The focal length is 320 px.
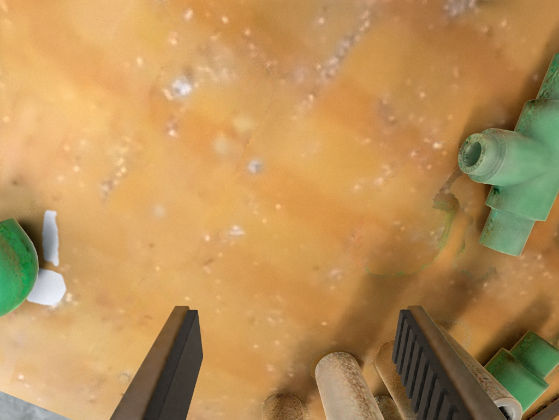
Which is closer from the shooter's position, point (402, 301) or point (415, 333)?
point (415, 333)

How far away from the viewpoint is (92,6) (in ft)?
0.465

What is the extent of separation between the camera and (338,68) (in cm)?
15.7

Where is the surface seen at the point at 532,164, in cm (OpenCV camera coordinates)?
(11.8, -2.1, 14.9)

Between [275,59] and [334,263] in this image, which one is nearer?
[275,59]

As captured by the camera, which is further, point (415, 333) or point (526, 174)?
point (526, 174)

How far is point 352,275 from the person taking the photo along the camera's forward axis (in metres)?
0.185

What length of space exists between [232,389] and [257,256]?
0.287 feet

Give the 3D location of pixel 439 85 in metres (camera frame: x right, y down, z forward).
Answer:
(0.082, -0.064, 0.164)

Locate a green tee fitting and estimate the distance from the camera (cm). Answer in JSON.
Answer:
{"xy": [514, 189], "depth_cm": 15.8}

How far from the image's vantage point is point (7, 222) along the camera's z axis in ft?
0.477

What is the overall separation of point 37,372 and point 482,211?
0.268 metres

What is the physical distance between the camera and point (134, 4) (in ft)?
0.469

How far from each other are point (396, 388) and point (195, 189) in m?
0.151

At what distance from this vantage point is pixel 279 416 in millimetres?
182

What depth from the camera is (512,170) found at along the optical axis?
0.150 meters

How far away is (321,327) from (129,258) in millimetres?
116

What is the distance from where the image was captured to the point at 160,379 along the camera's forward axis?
77 millimetres
